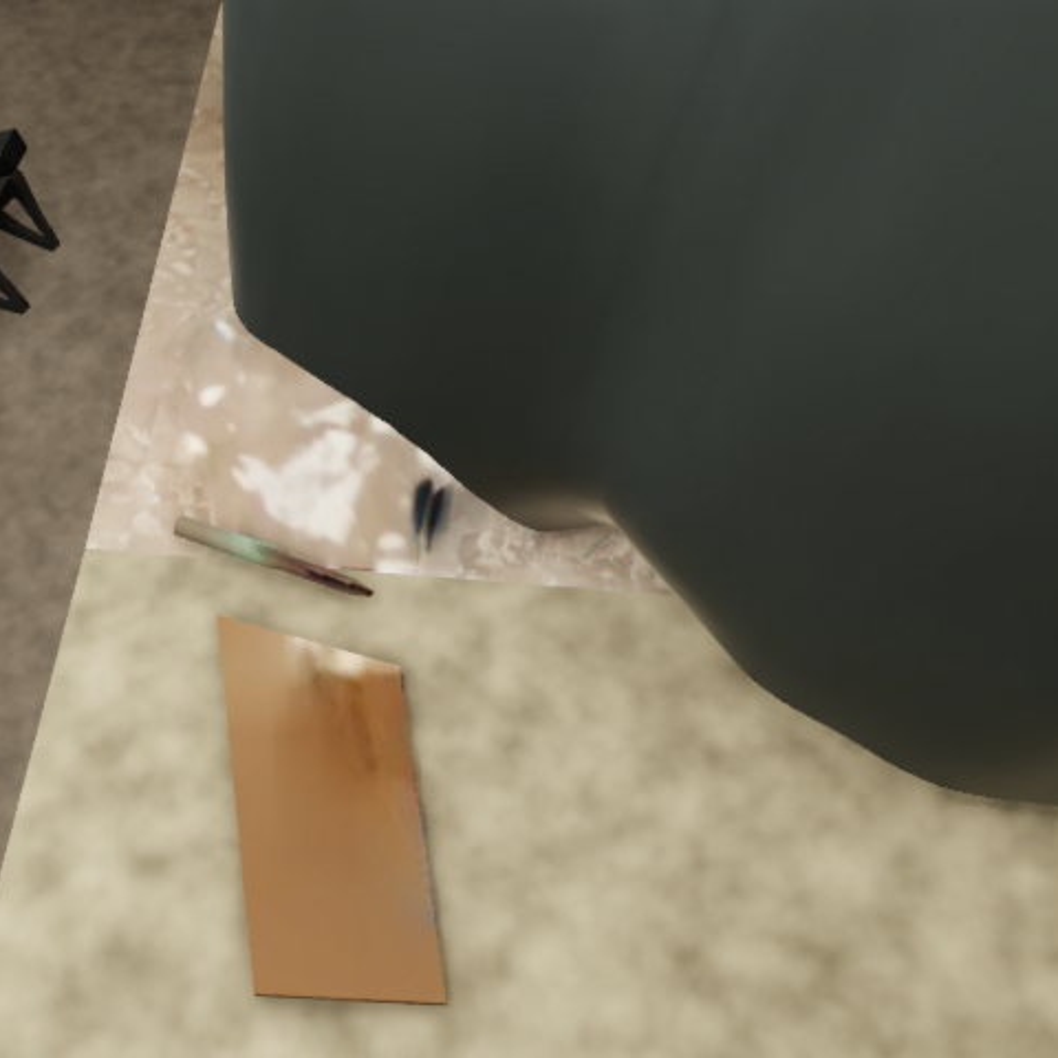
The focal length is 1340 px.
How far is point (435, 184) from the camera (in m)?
0.57
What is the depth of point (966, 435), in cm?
48.0
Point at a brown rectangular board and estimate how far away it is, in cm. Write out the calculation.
Pixel: (333, 803)
Edge pixels: (315, 641), (350, 1000)
Apparent size = √((350 − 315)² + (1000 − 641)²) = 361 px
Physical size ≈ 19.1 cm
Distance from the camera = focal length × physical size ÷ apparent size = 1340 × 19.1 ÷ 361 = 70.9 cm
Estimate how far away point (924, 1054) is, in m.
0.64
